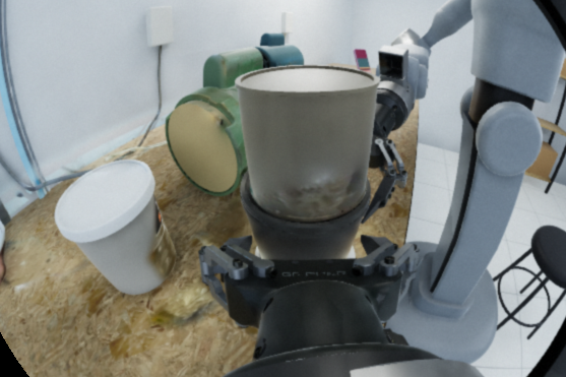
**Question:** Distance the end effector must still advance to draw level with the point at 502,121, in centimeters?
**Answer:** About 7.8 centimeters.

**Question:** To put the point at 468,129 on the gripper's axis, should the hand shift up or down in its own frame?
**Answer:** Go up.

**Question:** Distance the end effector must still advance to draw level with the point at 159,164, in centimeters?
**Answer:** About 24.8 centimeters.

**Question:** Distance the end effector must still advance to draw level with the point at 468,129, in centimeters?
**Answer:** About 21.2 centimeters.

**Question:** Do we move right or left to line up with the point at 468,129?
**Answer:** Confirmed: right.

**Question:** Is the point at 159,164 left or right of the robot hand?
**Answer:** I'd say left.

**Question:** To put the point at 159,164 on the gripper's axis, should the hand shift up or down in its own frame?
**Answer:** Move up.

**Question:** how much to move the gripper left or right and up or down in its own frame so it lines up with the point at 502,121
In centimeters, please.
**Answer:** You'd move 33.9 centimeters right and 14.0 centimeters up.

